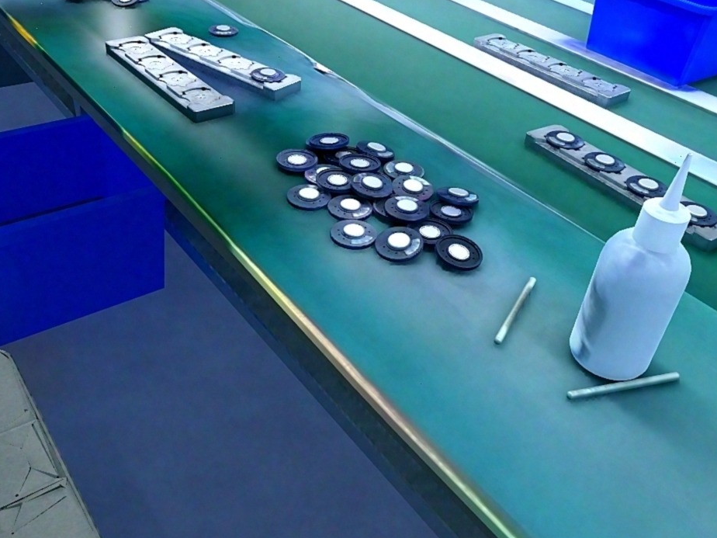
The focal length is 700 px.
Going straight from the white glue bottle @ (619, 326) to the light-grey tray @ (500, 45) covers 585 mm.
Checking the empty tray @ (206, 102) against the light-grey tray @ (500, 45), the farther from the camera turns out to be the light-grey tray.
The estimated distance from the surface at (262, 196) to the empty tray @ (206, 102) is 169 mm.
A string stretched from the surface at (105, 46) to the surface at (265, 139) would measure 294 mm.
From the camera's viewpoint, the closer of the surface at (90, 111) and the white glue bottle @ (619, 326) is the white glue bottle @ (619, 326).
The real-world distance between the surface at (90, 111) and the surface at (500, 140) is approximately 438 mm.
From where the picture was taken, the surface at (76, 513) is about 889 mm away.
